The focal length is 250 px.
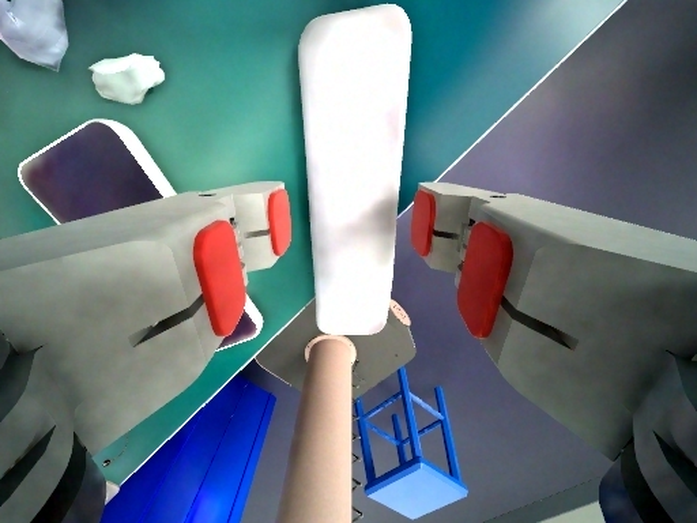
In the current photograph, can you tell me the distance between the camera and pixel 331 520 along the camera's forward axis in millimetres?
456

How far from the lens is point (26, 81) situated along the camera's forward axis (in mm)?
136

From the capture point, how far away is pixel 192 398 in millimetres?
243

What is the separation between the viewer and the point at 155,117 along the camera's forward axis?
0.14 metres

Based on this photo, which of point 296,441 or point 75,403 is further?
point 296,441

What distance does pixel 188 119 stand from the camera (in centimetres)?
14.3

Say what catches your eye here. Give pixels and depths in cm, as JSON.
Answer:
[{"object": "white rounded bar", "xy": [355, 211], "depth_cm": 15.3}, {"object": "small tissue scrap", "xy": [116, 86], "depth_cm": 13.0}]

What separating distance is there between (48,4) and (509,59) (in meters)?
0.23

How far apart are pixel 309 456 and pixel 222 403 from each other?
2.769ft

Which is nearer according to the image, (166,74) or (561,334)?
(561,334)

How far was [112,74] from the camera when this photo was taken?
0.13 meters

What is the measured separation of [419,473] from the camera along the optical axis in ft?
2.84

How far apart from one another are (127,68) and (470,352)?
1.44 m

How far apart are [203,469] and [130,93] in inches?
51.11

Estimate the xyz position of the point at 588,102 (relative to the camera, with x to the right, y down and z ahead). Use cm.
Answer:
(77.7, -51.3, 79.3)

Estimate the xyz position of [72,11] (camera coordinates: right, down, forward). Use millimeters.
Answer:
(-139, -126, 124)

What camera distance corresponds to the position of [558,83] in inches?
30.43

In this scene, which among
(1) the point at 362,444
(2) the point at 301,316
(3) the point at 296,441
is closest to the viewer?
(3) the point at 296,441
